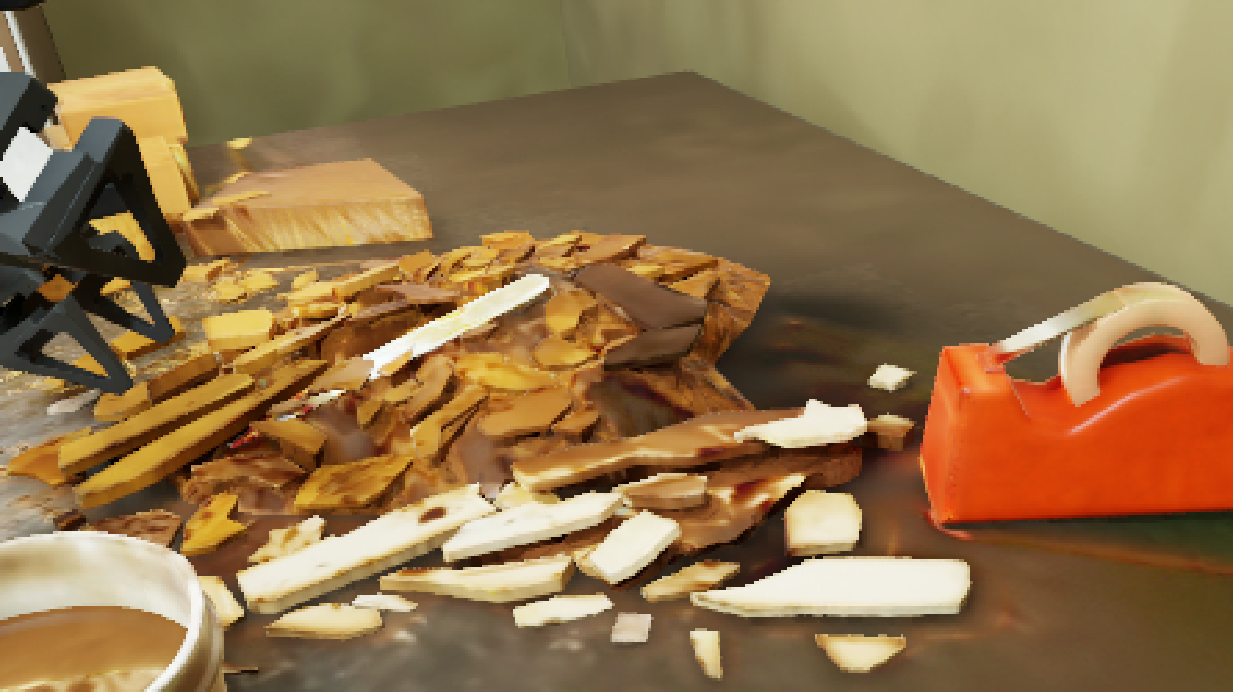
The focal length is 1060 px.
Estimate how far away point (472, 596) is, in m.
0.566
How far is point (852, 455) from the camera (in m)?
0.638
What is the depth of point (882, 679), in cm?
49.5
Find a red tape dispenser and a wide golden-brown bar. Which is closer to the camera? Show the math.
Red tape dispenser: at (1057, 449), depth: about 57.1 cm
Wide golden-brown bar: at (131, 435), depth: about 70.8 cm
Comparison: 57.1 < 70.8
Closer: red tape dispenser
